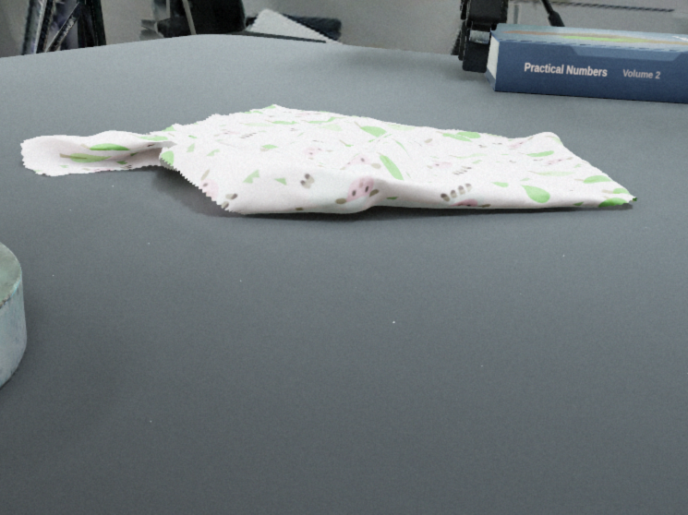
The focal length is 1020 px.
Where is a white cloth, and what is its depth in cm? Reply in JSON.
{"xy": [371, 168], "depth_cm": 45.8}
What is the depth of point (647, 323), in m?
0.325
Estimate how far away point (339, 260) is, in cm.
37.1
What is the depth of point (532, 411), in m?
0.258
